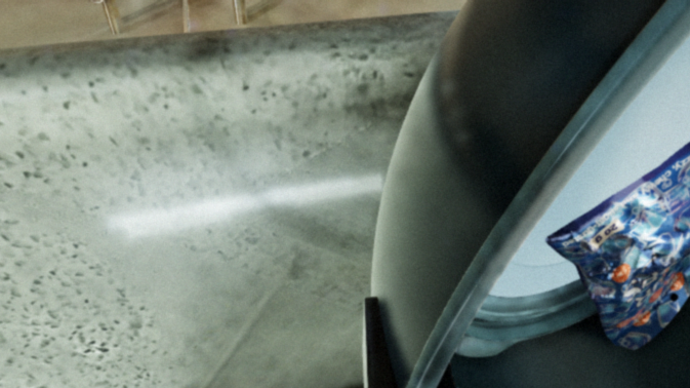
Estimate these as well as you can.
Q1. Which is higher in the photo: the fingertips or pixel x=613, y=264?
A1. In the photo, pixel x=613, y=264 appears higher than the fingertips.

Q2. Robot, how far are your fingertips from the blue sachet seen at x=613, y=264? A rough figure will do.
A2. 0.15 meters in a straight line.

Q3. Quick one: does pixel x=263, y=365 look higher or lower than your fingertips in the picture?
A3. Pixel x=263, y=365 is lower in the picture.

